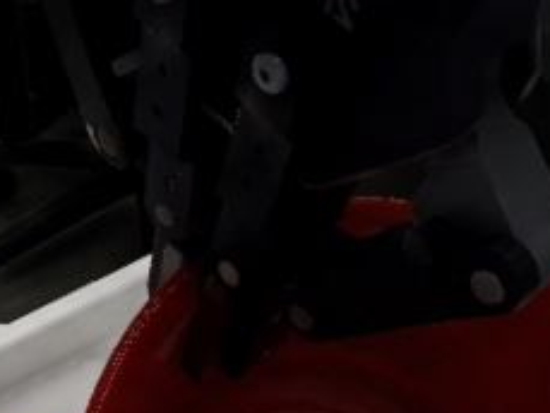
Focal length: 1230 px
If I'm looking through this camera, how far away is the surface at (190,224)?
Options: 24.2 centimeters | 12.5 centimeters | 3.3 centimeters | 6.5 centimeters
24.2 centimeters
Say whether the office chair at (13,34) sits closer to the lens than the surface at (224,82) does.
Options: No | Yes
No
the surface at (133,380) or the surface at (51,286) nearer to camera
Options: the surface at (133,380) | the surface at (51,286)
the surface at (133,380)
Give me the range from the camera to the surface at (97,123).
Options: 48.8 centimeters | 24.7 centimeters
24.7 centimeters
